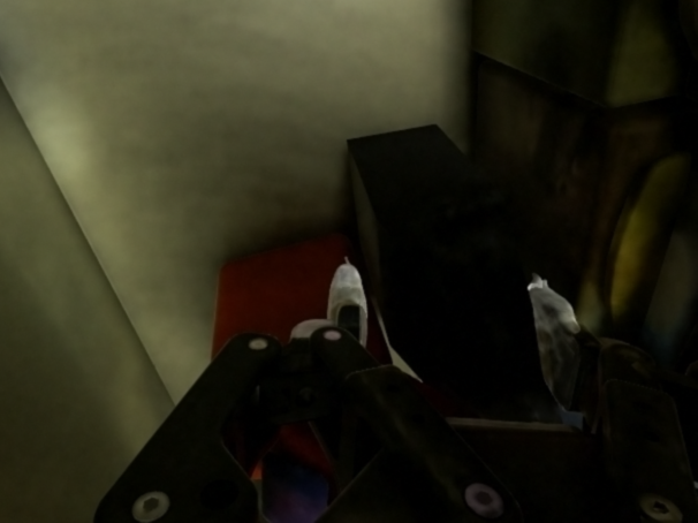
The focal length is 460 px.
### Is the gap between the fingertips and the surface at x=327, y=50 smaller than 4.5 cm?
No

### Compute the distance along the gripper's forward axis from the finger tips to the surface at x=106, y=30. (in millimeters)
30 mm

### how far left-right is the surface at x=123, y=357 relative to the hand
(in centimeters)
Left 15.1 cm

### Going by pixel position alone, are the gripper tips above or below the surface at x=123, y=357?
Above

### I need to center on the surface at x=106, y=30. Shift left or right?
Left

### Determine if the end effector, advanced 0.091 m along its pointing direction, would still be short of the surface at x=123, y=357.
No

